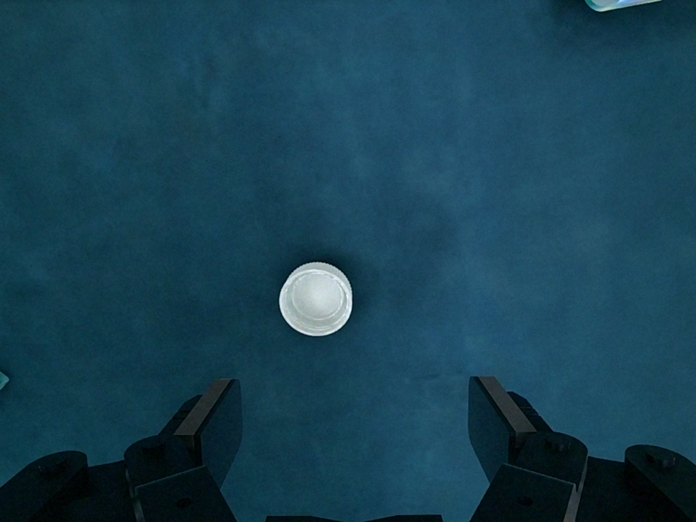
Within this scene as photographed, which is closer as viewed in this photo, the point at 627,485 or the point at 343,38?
the point at 627,485

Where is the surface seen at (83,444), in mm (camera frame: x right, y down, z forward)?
(-132, 92, 234)

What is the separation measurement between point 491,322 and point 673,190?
8.7cm

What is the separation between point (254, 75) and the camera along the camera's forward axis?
0.17 m

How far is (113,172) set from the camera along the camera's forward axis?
189 mm

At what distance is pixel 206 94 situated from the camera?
17.8cm

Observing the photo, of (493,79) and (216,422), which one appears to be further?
(493,79)

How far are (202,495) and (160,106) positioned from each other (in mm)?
150

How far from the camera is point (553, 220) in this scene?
0.614 feet

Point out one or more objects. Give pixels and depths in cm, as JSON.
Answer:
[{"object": "white bottle cap", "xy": [317, 287], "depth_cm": 19.9}]

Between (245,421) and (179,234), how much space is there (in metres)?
0.10

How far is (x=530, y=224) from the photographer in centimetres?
18.8

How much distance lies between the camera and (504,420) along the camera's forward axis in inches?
4.49

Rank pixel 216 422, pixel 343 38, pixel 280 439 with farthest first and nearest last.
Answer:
pixel 280 439
pixel 343 38
pixel 216 422

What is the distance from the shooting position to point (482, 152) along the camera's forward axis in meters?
0.18

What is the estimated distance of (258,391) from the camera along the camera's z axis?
0.719 ft

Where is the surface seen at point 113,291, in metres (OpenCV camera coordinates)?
(-0.104, 0.014, 0.206)
